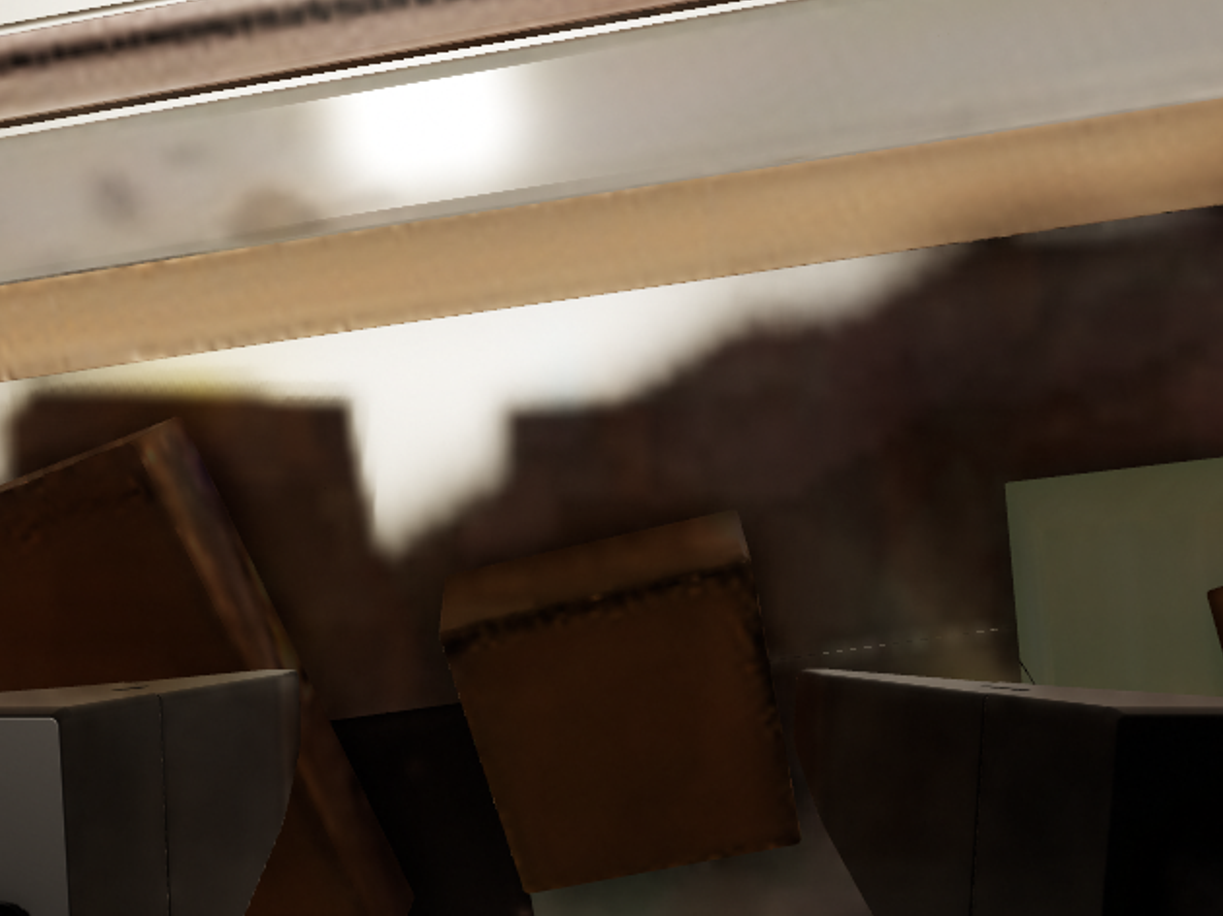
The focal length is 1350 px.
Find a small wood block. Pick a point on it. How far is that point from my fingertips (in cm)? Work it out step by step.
Where the fingertips would meet: at (547, 699), depth ≈ 17.3 cm
Small wood block: at (686, 752), depth ≈ 20.1 cm
Forward = object depth − fingertip depth = 20.1 − 17.3 = 2.8 cm
Right of the fingertips ≈ 2.2 cm
Down from the fingertips ≈ 1.5 cm
Straight-line distance = √(forward² + right² + down²) = √(2.8² + 2.2² + 1.5²) = 3.9 cm
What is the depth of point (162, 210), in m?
0.152
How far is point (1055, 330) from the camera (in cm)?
20.2
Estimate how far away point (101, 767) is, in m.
0.107
